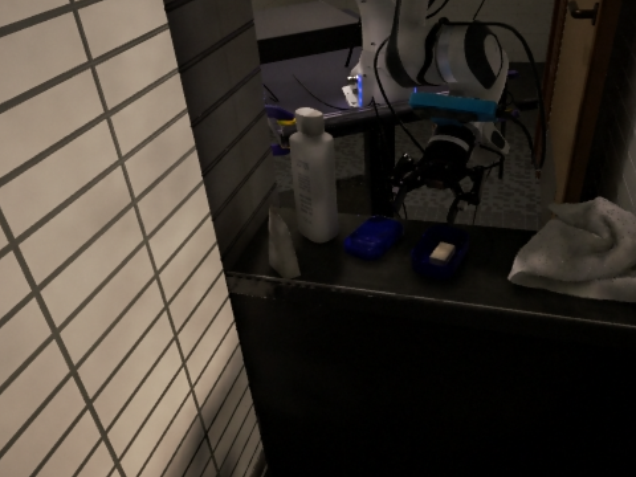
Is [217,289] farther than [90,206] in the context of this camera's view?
Yes

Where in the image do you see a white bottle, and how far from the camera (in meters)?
(310, 162), 0.849 meters

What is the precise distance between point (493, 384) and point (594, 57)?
115.3 centimetres

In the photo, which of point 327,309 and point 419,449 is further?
point 419,449

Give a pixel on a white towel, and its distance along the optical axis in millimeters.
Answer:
(616, 261), 758 millimeters

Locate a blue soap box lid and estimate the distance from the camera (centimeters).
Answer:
[376,243], 89.2 centimeters

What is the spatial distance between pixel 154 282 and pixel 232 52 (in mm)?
414

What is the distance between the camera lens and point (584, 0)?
1.877 meters

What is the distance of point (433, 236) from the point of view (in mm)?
914

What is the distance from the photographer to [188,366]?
3.635ft

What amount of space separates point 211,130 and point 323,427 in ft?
1.955

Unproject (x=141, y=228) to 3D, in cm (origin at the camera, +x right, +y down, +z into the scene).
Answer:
(-29.3, -1.7, 90.5)

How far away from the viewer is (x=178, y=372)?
1.068 metres

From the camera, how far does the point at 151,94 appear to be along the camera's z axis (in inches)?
35.19

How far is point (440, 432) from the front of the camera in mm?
949

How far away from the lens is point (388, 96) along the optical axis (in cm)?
131.7

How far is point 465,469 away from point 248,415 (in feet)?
2.094

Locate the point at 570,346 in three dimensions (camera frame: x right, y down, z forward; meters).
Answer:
(0.349, 0.149, 0.764)

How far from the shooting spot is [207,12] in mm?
744

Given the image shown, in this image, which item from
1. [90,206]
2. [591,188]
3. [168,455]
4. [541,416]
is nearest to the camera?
[90,206]
